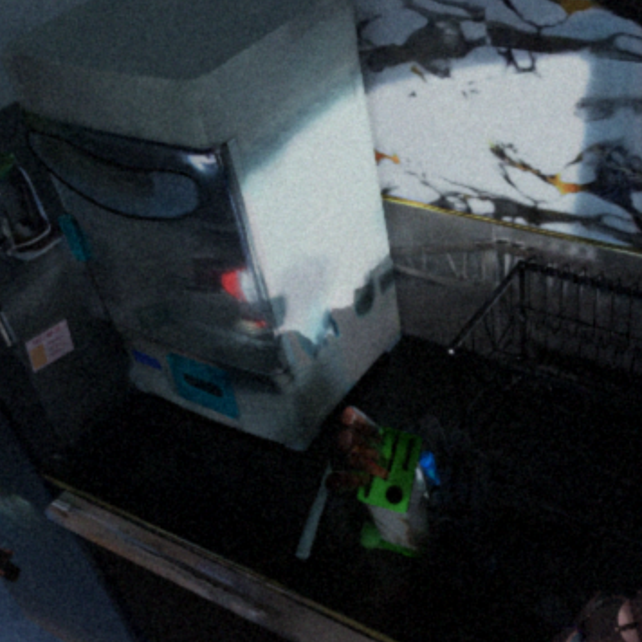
Is the white cabinet at (186, 188) farther from the camera than the clear container at (15, 222), or is it the other way around?
A. the white cabinet
B. the clear container

B

What's the camera's distance to the spot at pixel (632, 296)?
A. 0.12 m
B. 0.58 m
C. 0.27 m
D. 1.27 m

D

Depth to the spot at pixel (312, 38), please.
A. 1.30 m
B. 0.61 m

A

Depth estimate for the spot at pixel (141, 192), please.
A. 0.66 m
B. 1.31 m

B

Please determine how far apart the spot at pixel (29, 112) and the clear container at (15, 222) are.
A. 0.12 m
B. 0.22 m

B

From the camera, how far is the spot at pixel (29, 112)?
A. 0.76 m
B. 0.42 m
C. 0.23 m
D. 1.38 m

D

